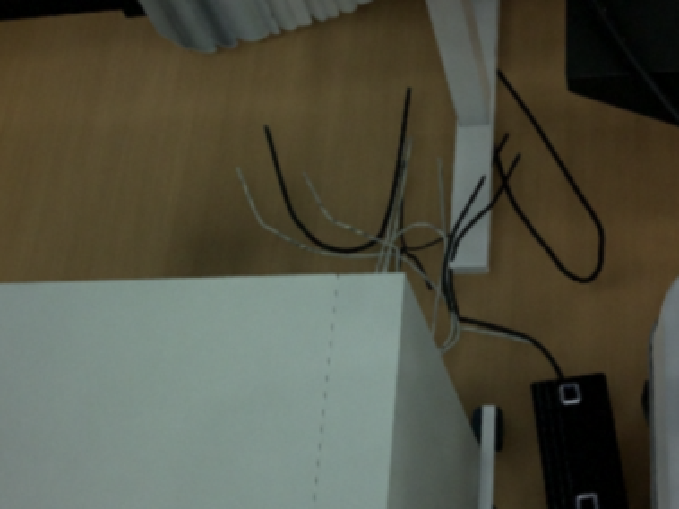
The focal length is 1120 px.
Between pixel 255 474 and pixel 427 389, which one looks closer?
pixel 255 474

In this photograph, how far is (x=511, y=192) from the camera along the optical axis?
69.80 inches

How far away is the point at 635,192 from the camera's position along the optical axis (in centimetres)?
172.5

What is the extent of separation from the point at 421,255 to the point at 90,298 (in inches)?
29.66

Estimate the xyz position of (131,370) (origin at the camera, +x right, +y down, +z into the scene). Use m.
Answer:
(-0.198, 0.110, 1.065)

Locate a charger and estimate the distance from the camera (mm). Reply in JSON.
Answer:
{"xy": [586, 434], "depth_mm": 1485}

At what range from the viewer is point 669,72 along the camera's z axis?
2.458 ft

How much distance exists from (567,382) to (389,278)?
0.573 metres

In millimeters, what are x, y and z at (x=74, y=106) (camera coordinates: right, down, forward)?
(-492, -274, 2095)

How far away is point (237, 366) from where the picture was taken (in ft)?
3.408

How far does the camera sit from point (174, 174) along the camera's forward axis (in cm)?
196.3

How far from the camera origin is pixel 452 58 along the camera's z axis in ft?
5.455

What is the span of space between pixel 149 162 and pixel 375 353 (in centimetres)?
107.7

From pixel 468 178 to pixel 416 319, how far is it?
716 millimetres

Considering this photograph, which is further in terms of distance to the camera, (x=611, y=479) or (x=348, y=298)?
(x=611, y=479)

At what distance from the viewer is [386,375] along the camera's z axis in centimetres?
99.7

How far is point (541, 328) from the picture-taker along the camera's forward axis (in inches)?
65.23

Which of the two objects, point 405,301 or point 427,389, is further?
point 427,389
